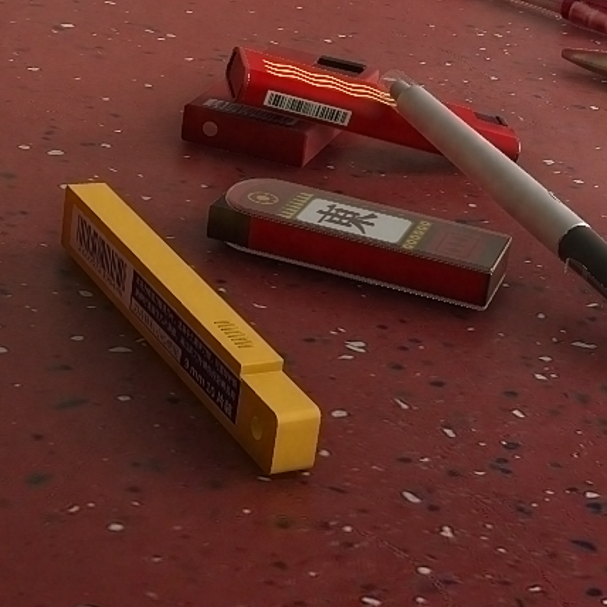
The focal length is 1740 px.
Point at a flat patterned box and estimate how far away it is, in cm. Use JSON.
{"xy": [255, 217], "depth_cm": 38.8}
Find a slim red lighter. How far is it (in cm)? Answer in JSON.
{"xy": [380, 122], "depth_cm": 45.3}
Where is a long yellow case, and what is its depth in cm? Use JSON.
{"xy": [94, 236], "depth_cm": 36.3}
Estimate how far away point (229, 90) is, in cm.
45.0
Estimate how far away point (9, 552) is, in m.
0.27
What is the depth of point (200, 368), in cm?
32.3
